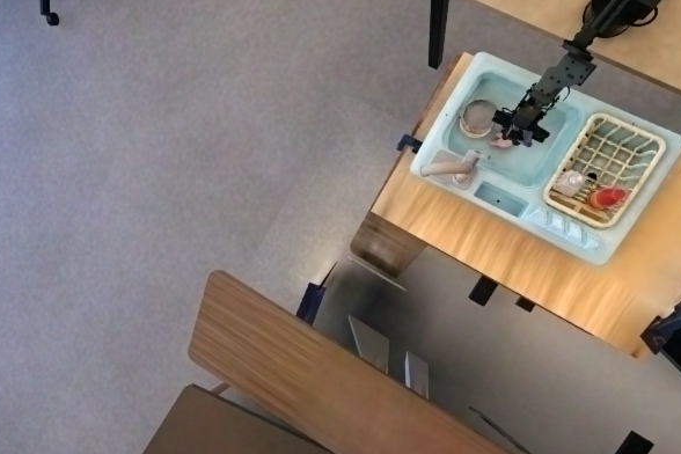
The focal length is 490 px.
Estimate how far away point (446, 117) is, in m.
0.975
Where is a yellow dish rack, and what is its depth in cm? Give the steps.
Pixel: (583, 214)
Opposite edges: (574, 216), (632, 126)
Apparent span = √((632 − 574)² + (216 − 126)²) = 107 px
Actual span ≈ 18.6 cm
Distance from the camera = focal length × actual span / apparent span = 490 × 18.6 / 107 = 85.2 cm
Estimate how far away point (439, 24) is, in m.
1.388
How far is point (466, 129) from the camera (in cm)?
98.1
